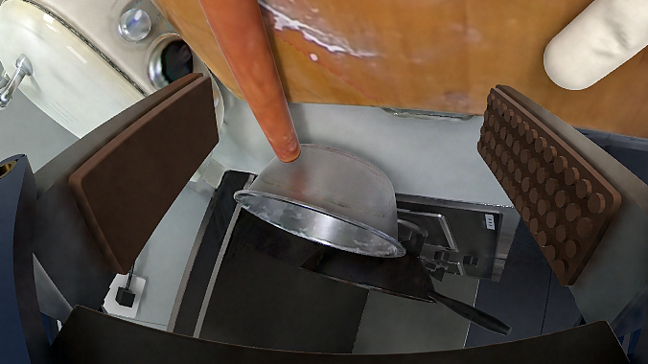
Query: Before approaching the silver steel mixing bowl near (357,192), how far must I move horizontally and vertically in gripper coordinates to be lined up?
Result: 0.1 centimetres to the right, 17.8 centimetres down
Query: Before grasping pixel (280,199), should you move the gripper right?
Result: no
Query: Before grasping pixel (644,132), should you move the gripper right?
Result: yes
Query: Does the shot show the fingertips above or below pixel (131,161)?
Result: above
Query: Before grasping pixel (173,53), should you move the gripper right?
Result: no
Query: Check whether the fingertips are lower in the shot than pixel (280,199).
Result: no
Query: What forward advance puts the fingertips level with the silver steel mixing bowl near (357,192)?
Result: approximately 20.4 centimetres
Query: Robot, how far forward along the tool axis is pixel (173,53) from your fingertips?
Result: approximately 16.1 centimetres
